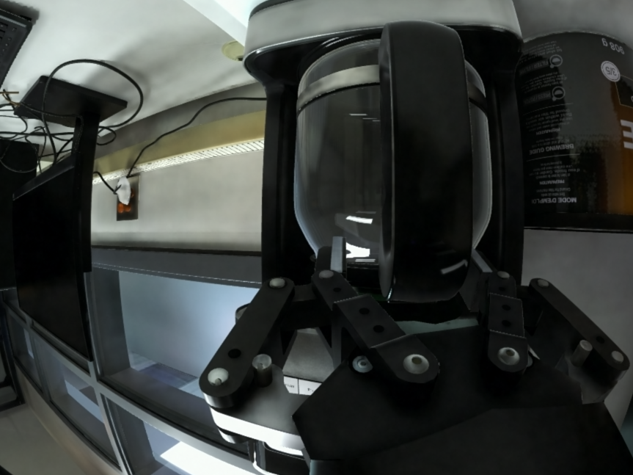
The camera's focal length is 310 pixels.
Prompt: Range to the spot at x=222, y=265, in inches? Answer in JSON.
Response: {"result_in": 24.5}

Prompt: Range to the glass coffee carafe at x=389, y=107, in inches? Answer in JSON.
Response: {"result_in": 6.2}

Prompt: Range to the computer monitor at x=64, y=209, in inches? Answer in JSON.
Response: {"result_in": 15.8}

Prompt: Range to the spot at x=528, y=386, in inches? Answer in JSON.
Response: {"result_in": 2.5}

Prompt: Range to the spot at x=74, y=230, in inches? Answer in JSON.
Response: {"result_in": 14.9}

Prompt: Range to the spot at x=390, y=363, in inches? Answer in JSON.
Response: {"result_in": 2.6}

